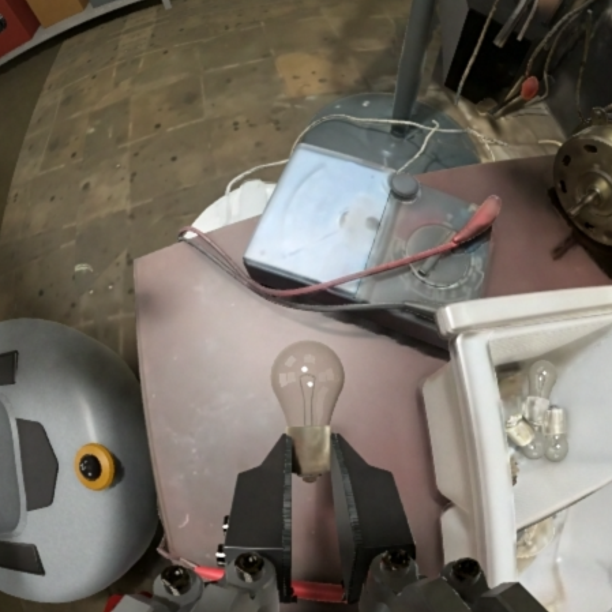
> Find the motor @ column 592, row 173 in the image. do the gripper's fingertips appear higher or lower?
lower
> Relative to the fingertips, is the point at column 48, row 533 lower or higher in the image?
lower
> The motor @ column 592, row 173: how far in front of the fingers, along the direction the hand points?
~91 millimeters
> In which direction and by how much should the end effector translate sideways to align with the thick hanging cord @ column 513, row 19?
right 167 millimeters
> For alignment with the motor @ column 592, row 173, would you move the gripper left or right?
right
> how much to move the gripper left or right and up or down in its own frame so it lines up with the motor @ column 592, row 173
right 199 millimeters, then up 129 millimeters
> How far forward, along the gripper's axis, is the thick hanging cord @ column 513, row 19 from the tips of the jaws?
~127 millimeters
